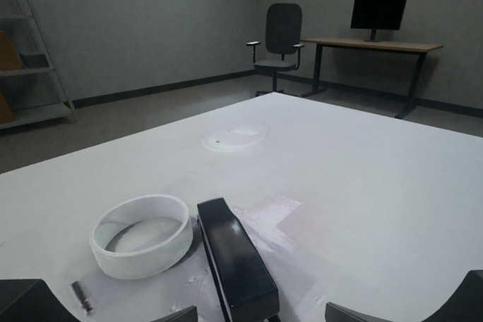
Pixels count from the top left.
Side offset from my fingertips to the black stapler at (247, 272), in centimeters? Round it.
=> 1 centimeter to the left, approximately.
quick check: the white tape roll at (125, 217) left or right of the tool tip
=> Easy: left.
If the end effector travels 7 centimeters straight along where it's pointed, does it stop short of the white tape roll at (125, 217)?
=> Yes
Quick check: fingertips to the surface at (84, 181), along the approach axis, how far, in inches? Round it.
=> 10 inches more.
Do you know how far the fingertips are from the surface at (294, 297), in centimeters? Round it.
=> Approximately 10 centimeters.
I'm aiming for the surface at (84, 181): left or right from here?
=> I'd say left.
